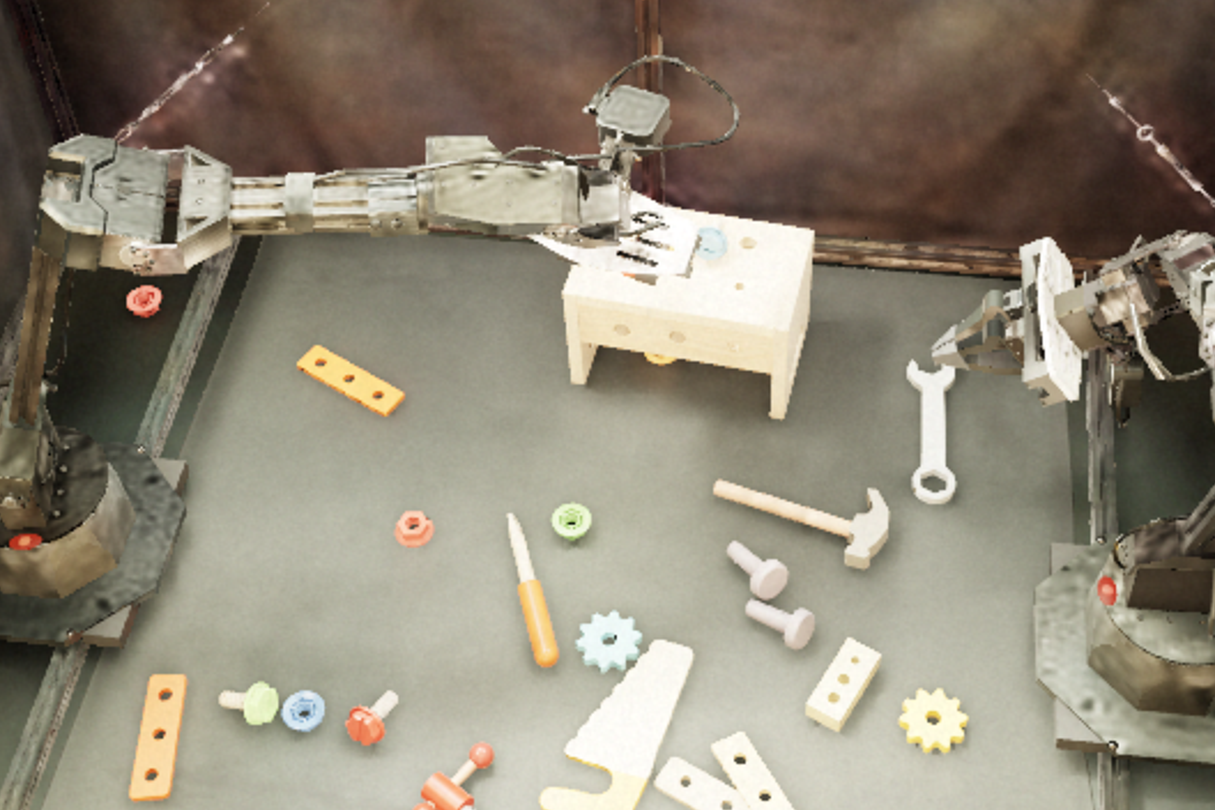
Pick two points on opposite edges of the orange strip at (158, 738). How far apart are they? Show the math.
Real span ≈ 10.9 cm
Edges: (148, 800), (170, 674)
Apparent span = √((170 - 148)² + (800 - 674)²) = 128 px
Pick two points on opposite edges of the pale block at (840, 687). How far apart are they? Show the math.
Real span ≈ 7.4 cm
Edges: (820, 722), (866, 646)
Apparent span = √((866 - 820)² + (722 - 646)²) = 89 px
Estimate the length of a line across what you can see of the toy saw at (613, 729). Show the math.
Real span ≈ 6.1 cm
Edges: (589, 718), (657, 749)
Apparent span = √((657 - 589)² + (749 - 718)²) = 75 px
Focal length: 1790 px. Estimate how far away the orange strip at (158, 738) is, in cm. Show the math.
Distance from the camera = focal length × real span / apparent span = 1790 × 10.9 / 128 = 152.4 cm
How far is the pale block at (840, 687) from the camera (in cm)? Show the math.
Distance from the camera = focal length × real span / apparent span = 1790 × 7.4 / 89 = 148.8 cm
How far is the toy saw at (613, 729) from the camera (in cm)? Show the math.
Distance from the camera = focal length × real span / apparent span = 1790 × 6.1 / 75 = 145.6 cm
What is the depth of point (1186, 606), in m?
1.369
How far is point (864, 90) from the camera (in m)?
1.640
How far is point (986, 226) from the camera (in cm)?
174.6
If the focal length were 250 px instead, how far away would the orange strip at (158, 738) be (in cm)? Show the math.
Distance from the camera = focal length × real span / apparent span = 250 × 10.9 / 128 = 21.3 cm
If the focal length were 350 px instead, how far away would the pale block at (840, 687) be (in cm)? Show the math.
Distance from the camera = focal length × real span / apparent span = 350 × 7.4 / 89 = 29.1 cm
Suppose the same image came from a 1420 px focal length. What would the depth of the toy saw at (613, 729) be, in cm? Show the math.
Distance from the camera = focal length × real span / apparent span = 1420 × 6.1 / 75 = 115.5 cm
